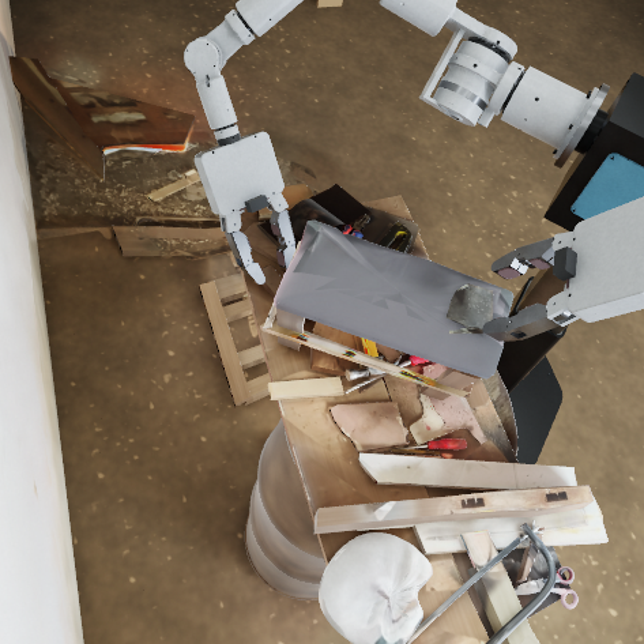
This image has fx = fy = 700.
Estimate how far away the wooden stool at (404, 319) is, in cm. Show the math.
Physical span ~ 39.3 cm
Opposite edges: (283, 277), (500, 353)
Span in the image = sqrt((500 - 283)**2 + (353 - 277)**2) = 230 px
Distance from the camera = focal length * physical span / span in the image = 700 * 39.3 / 230 = 119.6 cm
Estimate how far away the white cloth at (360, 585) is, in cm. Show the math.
Physical span ~ 16.6 cm
Opposite edges: (321, 577), (417, 598)
Span in the image = sqrt((417 - 321)**2 + (598 - 577)**2) = 98 px
Distance from the camera = focal length * physical span / span in the image = 700 * 16.6 / 98 = 118.6 cm
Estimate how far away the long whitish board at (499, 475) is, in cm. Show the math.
Physical span ~ 43.9 cm
Opposite edges: (362, 468), (575, 480)
Span in the image = sqrt((575 - 362)**2 + (480 - 468)**2) = 213 px
Distance from the camera = focal length * physical span / span in the image = 700 * 43.9 / 213 = 144.3 cm
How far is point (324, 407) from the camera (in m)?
1.39
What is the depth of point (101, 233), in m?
2.64
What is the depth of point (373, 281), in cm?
120.2
